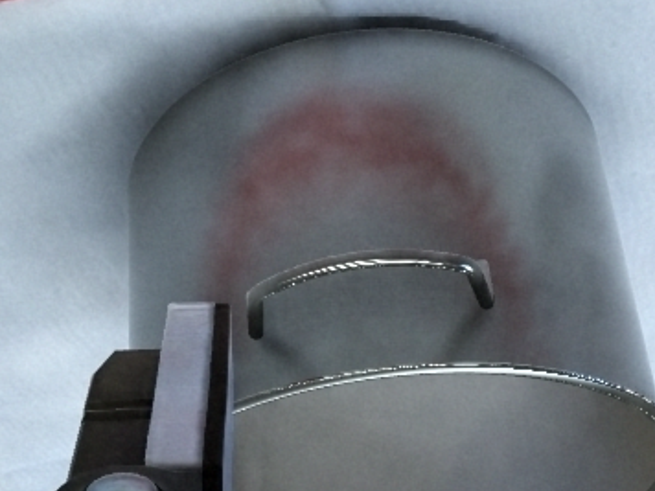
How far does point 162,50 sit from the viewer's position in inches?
9.96

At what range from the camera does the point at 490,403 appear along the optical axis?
30.3 centimetres

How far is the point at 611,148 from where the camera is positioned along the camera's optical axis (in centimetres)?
28.8

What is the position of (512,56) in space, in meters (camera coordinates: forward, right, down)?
(0.255, 0.031, -0.032)

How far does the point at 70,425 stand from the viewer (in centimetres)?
36.9

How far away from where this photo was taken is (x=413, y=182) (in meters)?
0.23

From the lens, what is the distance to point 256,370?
220mm

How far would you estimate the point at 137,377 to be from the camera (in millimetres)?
145

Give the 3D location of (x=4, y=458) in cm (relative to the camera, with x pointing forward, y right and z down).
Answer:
(38.2, -8.3, 5.5)

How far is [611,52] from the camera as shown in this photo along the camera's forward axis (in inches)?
10.43

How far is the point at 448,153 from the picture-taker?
23.6 cm
